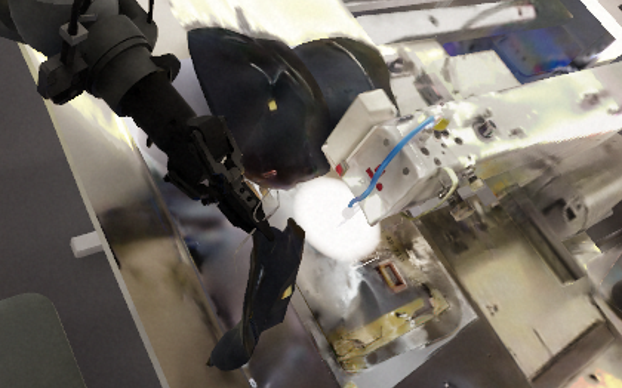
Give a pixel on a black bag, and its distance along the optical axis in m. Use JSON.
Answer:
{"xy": [239, 345], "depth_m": 0.525}

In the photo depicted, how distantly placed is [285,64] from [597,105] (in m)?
0.574

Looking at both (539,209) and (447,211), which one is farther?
(539,209)

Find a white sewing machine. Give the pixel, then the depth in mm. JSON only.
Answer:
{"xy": [523, 314], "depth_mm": 1028}

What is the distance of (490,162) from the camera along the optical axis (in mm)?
820

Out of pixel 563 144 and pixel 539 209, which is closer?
pixel 563 144

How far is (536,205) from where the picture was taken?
1.218m

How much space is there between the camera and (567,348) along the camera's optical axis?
1.029 metres

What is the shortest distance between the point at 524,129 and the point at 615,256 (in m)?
0.480

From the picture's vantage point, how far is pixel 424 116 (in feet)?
2.461

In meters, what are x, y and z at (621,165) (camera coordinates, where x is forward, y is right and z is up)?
(1.267, 0.701, 0.062)

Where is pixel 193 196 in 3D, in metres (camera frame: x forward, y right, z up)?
(0.486, -0.114, -0.002)

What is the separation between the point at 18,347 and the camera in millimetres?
1044

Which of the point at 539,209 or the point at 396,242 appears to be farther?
the point at 539,209

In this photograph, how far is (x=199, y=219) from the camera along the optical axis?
0.830m

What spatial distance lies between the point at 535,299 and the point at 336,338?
47.1 cm

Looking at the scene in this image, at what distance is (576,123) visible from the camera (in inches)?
37.22

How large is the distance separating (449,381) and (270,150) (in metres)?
0.504

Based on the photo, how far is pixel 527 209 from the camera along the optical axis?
1.092 meters
